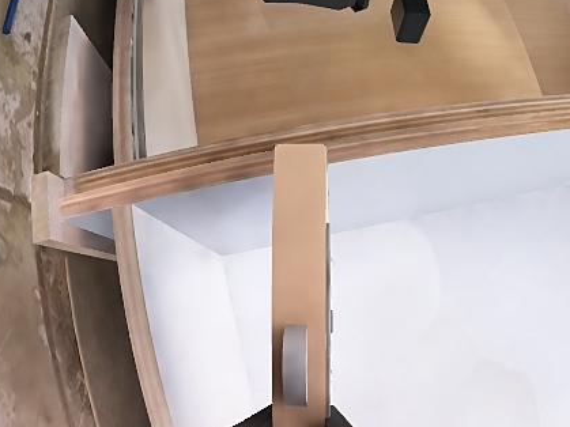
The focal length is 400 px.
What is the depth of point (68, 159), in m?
0.271
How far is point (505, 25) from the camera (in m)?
0.741
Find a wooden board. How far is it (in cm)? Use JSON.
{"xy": [305, 288], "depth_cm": 10.7}
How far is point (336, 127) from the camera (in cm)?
29.2
